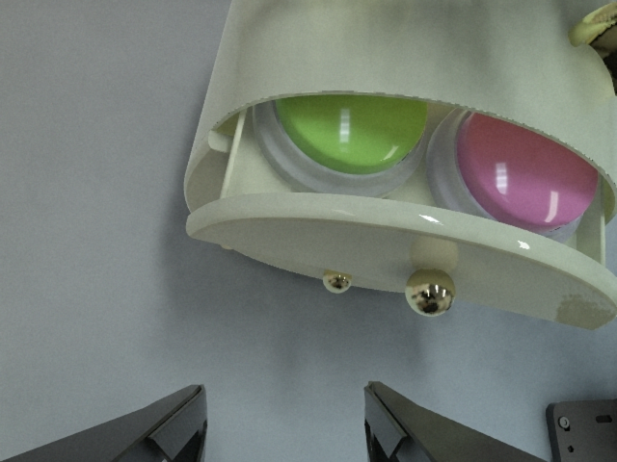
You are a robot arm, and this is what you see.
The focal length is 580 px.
Q1. Pick the nearer of point <388, 155> and point <34, 401>.
A1. point <388, 155>

Q2. Pick the nearer of point <391, 30> and point <192, 44>.
A2. point <391, 30>

Q3. Pick the nearer of point <329, 400> and point <430, 273>.
A3. point <430, 273>

Q4. How far into the scene is point <407, 370>, counting from the camera? Report lengths in mm.
A4. 444 mm

Q5. How far are point <407, 370> and point <34, 401> from each other? Report lengths in mm.
A5. 264 mm

